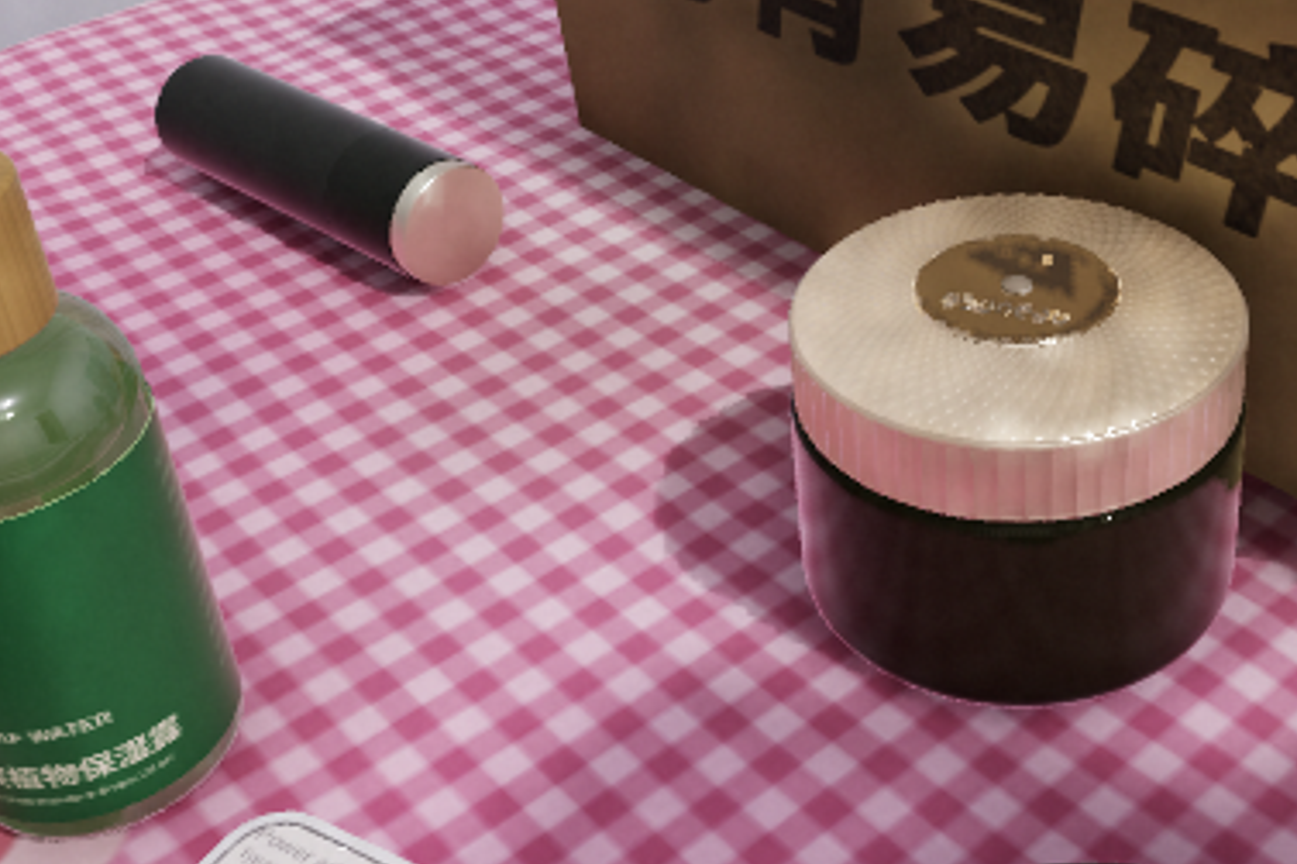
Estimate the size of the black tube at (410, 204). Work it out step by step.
Real span ≈ 2.9 cm
Opposite edges: (334, 166), (494, 246)
Span in pixels = sqrt((494 - 334)^2 + (246 - 166)^2) = 179 px
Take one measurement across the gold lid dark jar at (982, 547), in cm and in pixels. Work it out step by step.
Real span ≈ 5.1 cm
Opposite edges: (802, 546), (1234, 549)
Span in pixels = sqrt((1234 - 802)^2 + (549 - 546)^2) = 432 px
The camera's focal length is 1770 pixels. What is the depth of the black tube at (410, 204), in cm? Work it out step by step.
Depth = focal length * real span / span in pixels = 1770 * 2.9 / 179 = 28.7 cm
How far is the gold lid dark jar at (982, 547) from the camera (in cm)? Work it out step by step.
Depth = focal length * real span / span in pixels = 1770 * 5.1 / 432 = 20.9 cm
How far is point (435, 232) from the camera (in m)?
0.285
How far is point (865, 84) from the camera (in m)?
0.266
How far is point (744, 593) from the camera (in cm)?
22.6
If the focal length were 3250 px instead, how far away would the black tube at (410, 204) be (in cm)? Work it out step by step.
Depth = focal length * real span / span in pixels = 3250 * 2.9 / 179 = 52.7 cm
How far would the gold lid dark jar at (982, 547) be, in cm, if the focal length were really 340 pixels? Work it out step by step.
Depth = focal length * real span / span in pixels = 340 * 5.1 / 432 = 4.0 cm
